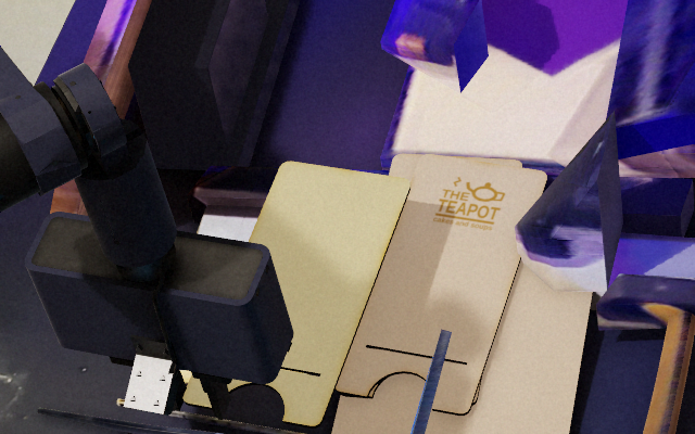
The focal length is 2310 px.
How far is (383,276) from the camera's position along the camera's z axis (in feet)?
5.351

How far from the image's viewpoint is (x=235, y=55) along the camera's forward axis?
1.759m

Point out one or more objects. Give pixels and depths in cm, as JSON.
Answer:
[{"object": "hammer", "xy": [633, 311], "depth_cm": 156.3}]

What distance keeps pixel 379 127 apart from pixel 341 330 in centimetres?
28.6

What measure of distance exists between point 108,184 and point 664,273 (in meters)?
0.468

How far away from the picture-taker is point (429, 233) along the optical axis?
164.7 centimetres

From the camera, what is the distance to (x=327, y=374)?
4.965 ft

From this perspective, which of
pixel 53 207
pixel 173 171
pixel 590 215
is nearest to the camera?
pixel 590 215

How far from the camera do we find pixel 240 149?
174.6 centimetres

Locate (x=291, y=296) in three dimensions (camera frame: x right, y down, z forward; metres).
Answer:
(-0.038, 0.054, 1.559)

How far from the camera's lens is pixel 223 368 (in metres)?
1.423

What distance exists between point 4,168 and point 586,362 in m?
0.499

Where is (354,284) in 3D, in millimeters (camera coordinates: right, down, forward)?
(5, 46, 1557)

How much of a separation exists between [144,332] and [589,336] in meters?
0.345

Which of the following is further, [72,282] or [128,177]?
[72,282]

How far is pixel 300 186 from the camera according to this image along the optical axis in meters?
1.620

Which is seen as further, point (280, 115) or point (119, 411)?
point (280, 115)

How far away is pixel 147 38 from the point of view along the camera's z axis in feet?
5.652
